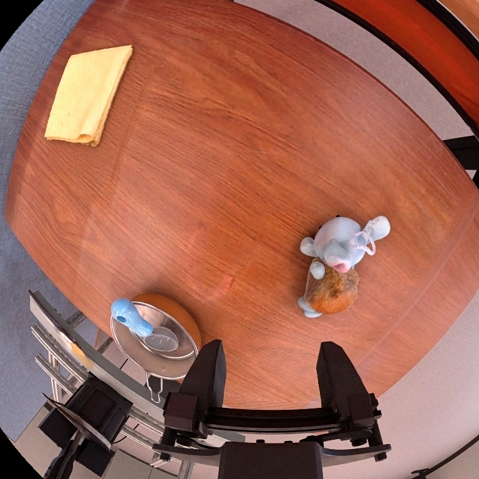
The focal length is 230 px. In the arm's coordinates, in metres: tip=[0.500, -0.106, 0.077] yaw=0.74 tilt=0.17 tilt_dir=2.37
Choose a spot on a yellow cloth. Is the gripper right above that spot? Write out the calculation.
Yellow cloth: at (90, 102)
Spot straight below the gripper: (272, 291)
Error right in the image: about -0.181 m
Error up in the image: about 0.188 m
Image right, in the arm's axes = (cos(yaw), sin(yaw)) = (cos(0.74), sin(0.74)) = (0.738, 0.674)
Image up, in the arm's axes = (-sin(yaw), cos(yaw)) = (-0.674, 0.738)
Move = error right * image right + error up * image up = -0.181 * (0.738, 0.674) + 0.188 * (-0.674, 0.738) = (-0.260, 0.017) m
Goal = tip + move = (0.500, -0.106) + (-0.260, 0.017) = (0.240, -0.089) m
Distance to move = sqrt((-0.260)^2 + 0.017^2) = 0.261 m
Lined up (within 0.02 m)? 0.261 >= 0.02, so no
